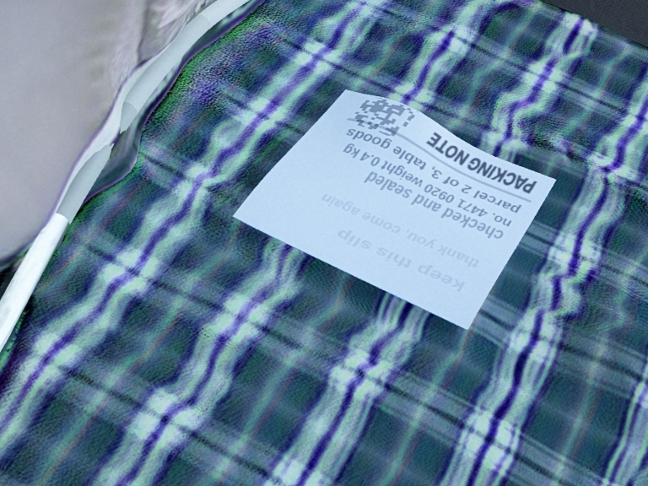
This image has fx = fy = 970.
1. Who's farther from the camera here, the white cord at (38, 252) or the white paper slip at (384, 160)?
Between the white cord at (38, 252) and the white paper slip at (384, 160), the one lying at greater depth is the white paper slip.
2. Estimate how far from the lens the spot at (55, 391) is. (in m) Roughly is fine.
As far as I can tell, the spot at (55, 391) is 0.26 metres from the camera.
3. Compute the depth of the spot at (17, 132) in camera coordinates. (in m) Roughly is fine.
The camera is separated from the spot at (17, 132) by 0.26 metres.
4. Given the spot at (37, 22) and the spot at (508, 82), return the one farther from the camera.
Seen from the camera, of the spot at (37, 22) and the spot at (508, 82) the further one is the spot at (508, 82).
5. Compare the depth of the spot at (269, 140) and the spot at (471, 467). Which is farther?
Out of the spot at (269, 140) and the spot at (471, 467), the one further from the camera is the spot at (269, 140).
6. I want to know how far the spot at (298, 300) is from the camera. (in m) Roughly is fine.
The camera sees the spot at (298, 300) at a depth of 0.29 metres.
7. How far do you reckon the white cord at (38, 252) is from the white paper slip at (384, 160) (m)? Roughly is fine.
Between the white cord at (38, 252) and the white paper slip at (384, 160), the distance is 0.12 metres.
8. What's the straight distance from the spot at (37, 22) over to the spot at (471, 467) (m)? Roughly is fine.
distance from the spot at (37, 22) to the spot at (471, 467) is roughly 0.17 metres
